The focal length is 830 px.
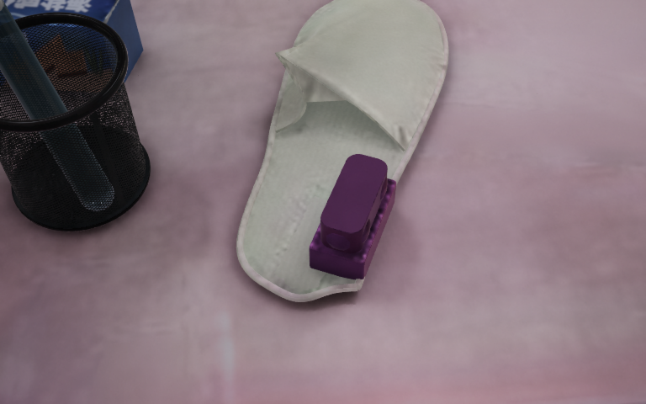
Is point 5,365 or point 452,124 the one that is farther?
point 452,124

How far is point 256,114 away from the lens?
552 millimetres

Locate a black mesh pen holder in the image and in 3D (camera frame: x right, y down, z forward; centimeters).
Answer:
[44,206], at (-16.0, 0.3, 47.8)

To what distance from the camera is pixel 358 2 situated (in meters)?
0.601

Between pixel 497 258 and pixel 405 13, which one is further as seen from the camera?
pixel 405 13

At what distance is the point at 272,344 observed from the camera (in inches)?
17.49

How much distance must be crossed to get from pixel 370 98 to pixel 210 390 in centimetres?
20.9

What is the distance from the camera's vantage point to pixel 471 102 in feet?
1.829

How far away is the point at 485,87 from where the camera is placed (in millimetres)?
566

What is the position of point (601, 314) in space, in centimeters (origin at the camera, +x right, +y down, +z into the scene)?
(15.2, 6.1, 45.4)

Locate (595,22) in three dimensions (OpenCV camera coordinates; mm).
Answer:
(200, -131, 608)

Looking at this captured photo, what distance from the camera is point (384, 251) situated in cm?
48.2

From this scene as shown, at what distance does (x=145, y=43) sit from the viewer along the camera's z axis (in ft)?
1.963

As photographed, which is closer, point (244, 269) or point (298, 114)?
point (244, 269)

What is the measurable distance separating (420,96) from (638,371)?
218 millimetres

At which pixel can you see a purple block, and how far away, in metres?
(356, 194), 0.451 metres

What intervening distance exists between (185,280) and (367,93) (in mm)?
165

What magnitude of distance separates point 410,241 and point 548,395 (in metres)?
0.116

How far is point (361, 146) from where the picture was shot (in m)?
0.525
